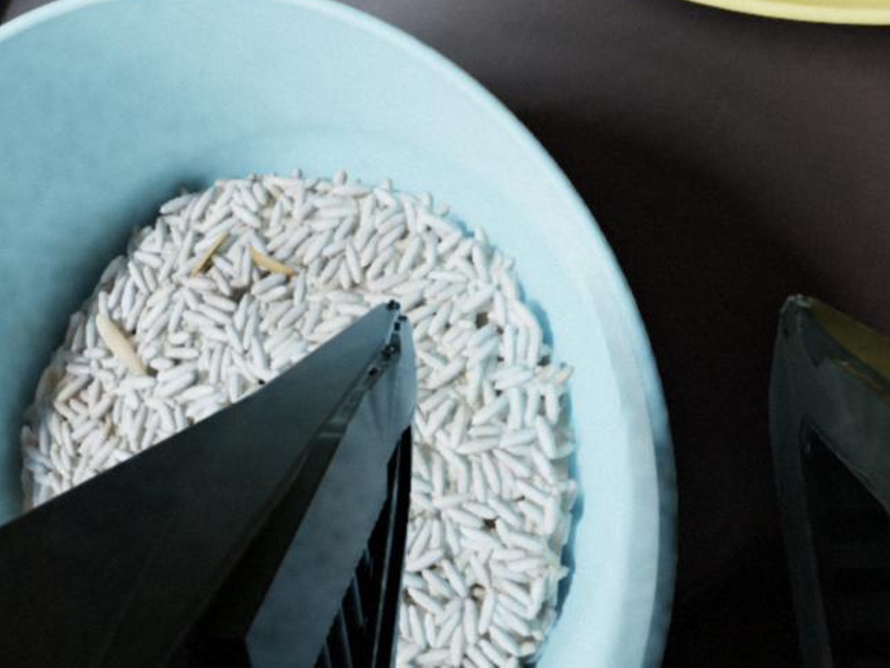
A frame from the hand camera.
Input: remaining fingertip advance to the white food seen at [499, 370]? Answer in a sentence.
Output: Projected onto the approach axis, the distance from the fingertips to the white food seen at [499, 370] comes to 29 mm.
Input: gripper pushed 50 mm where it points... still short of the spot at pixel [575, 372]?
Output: No
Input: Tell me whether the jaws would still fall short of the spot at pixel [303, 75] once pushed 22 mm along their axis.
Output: Yes
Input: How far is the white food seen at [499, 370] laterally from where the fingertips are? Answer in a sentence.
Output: The horizontal offset in the image from the tool tip to the white food seen at [499, 370] is 10 mm left.
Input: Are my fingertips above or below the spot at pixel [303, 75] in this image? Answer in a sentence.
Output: The fingertips appear below the spot at pixel [303, 75] in the image.
